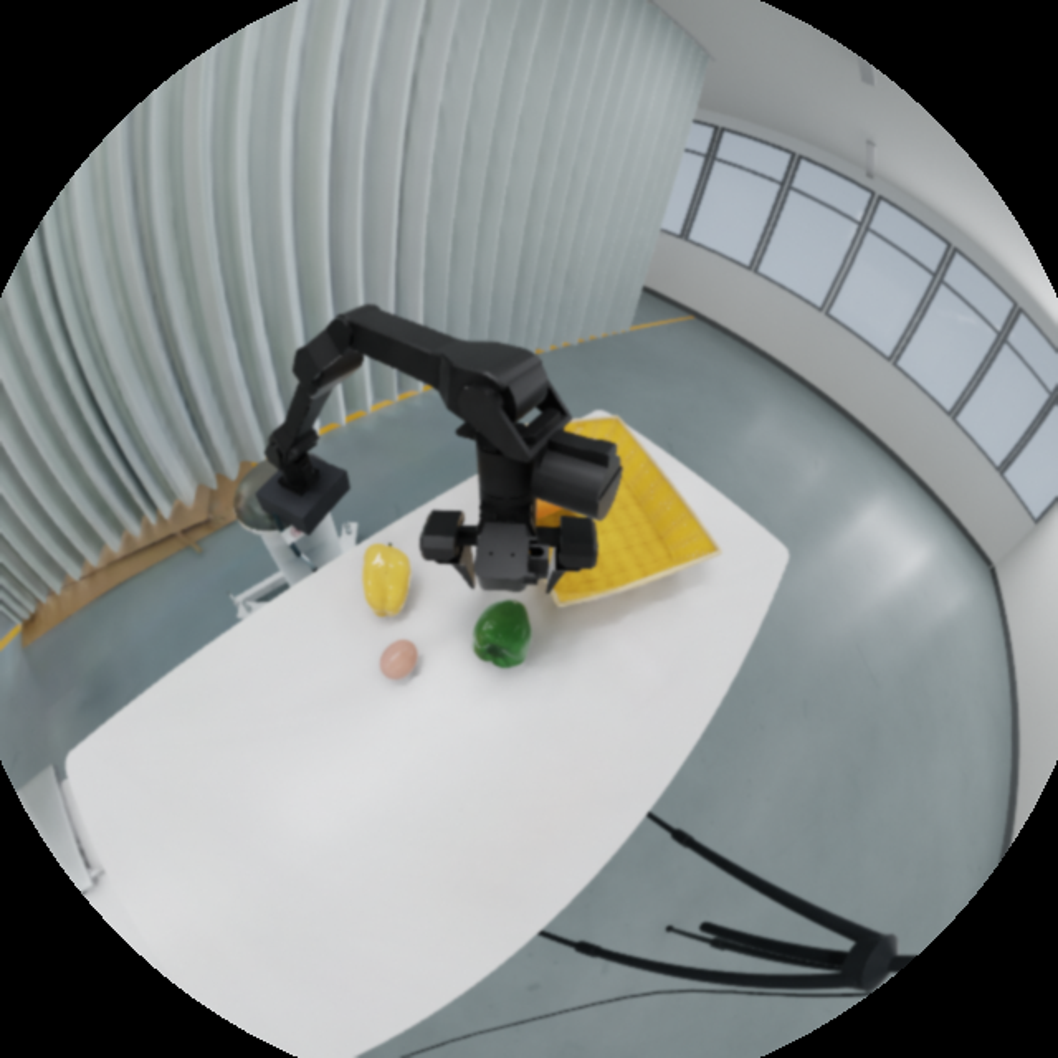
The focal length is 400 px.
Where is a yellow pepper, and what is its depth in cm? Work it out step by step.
Location: (384, 599)
Endpoints: (386, 545), (386, 614)
Size in the image = 614 - 545 = 69 px
Actual size: about 9.7 cm
Distance = focal length * actual size / size in the image = 400 * 9.7 / 69 = 56.2 cm
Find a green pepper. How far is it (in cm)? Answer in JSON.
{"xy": [509, 643], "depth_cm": 48.2}
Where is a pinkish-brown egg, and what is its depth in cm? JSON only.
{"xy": [399, 668], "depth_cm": 47.1}
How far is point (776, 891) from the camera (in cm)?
34.3
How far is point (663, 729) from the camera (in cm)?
50.8
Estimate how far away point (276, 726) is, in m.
0.412
